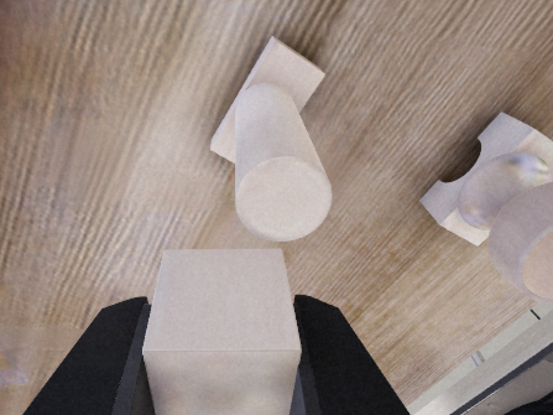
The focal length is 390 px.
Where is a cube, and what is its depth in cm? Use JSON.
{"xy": [214, 306], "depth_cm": 8.0}
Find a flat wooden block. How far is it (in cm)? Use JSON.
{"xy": [300, 71], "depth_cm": 18.5}
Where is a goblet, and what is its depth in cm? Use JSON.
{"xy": [515, 202], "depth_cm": 16.3}
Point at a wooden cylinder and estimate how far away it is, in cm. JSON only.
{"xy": [275, 154], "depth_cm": 11.5}
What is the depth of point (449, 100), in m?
0.207
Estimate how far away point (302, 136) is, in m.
0.132
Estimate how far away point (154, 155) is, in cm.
22.6
